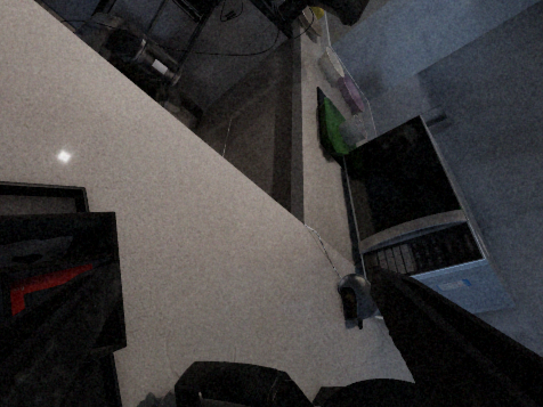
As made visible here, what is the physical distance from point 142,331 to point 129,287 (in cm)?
5.1

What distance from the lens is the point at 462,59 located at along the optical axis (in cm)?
154.7

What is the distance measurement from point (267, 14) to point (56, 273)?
4.320 feet

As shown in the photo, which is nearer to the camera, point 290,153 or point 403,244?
point 403,244

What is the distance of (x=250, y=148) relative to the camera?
3.868 ft

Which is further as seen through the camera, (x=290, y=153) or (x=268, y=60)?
(x=268, y=60)

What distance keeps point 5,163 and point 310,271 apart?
56.1 cm

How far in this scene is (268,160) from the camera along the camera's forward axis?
104.5 cm

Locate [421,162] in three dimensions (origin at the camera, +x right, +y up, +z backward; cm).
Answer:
(40.5, 11.2, -90.8)

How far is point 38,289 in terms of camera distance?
0.223m

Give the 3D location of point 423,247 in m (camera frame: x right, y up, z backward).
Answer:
(0.357, -0.109, -0.779)

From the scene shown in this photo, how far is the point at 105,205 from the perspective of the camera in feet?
1.151

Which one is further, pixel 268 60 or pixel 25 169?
pixel 268 60

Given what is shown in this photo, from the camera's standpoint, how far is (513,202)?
1.069m

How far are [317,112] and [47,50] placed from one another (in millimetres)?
919

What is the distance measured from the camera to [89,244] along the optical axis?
278 mm

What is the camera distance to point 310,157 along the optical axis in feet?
3.067
